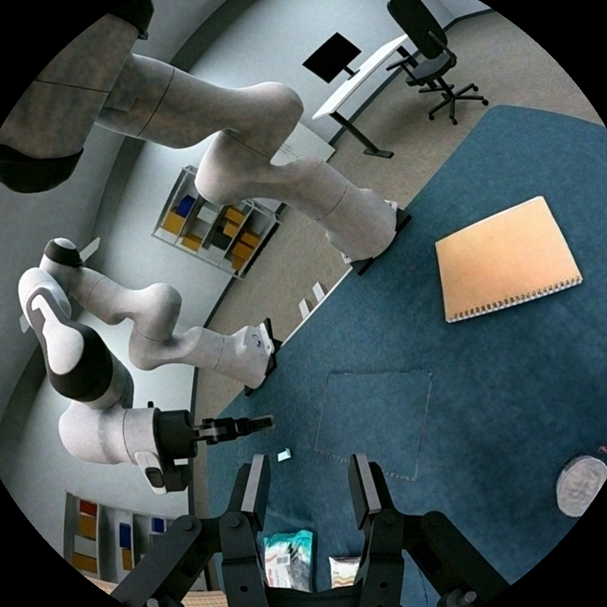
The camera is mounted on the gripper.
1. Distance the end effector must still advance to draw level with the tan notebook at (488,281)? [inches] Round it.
7 inches
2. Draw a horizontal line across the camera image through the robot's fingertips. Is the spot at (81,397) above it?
yes
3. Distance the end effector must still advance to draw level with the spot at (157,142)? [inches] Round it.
8 inches
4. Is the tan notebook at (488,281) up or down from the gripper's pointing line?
up
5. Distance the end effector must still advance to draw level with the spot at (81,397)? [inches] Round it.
3 inches
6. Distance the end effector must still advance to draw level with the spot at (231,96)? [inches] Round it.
8 inches
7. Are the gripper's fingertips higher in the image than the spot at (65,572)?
yes
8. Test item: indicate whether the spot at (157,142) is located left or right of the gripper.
left
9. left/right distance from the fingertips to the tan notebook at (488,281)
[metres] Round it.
right: 0.25 metres
